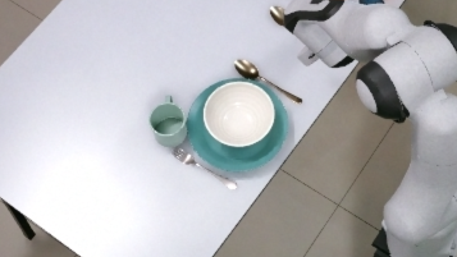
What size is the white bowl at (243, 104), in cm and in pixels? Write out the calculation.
Physical size ≈ 17.1 cm
Endpoints: (203, 114), (275, 114)
Size in pixels = 275 − 203 = 72 px
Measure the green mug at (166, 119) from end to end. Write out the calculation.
Physical size ≈ 11.0 cm
Endpoints: (158, 103), (179, 144)
Size in pixels = √((179 − 158)² + (144 − 103)²) = 46 px
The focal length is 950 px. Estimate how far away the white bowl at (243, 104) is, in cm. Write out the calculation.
Depth = focal length × physical size / size in pixels = 950 × 17.1 / 72 = 225.6 cm
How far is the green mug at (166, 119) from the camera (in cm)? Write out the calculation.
Depth = focal length × physical size / size in pixels = 950 × 11.0 / 46 = 227.2 cm
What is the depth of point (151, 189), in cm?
226.6
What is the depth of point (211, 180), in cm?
227.1
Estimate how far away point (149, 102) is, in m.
2.362
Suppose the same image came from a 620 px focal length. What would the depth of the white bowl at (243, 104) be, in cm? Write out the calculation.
Depth = focal length × physical size / size in pixels = 620 × 17.1 / 72 = 147.2 cm
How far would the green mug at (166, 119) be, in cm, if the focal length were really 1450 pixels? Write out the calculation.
Depth = focal length × physical size / size in pixels = 1450 × 11.0 / 46 = 346.7 cm
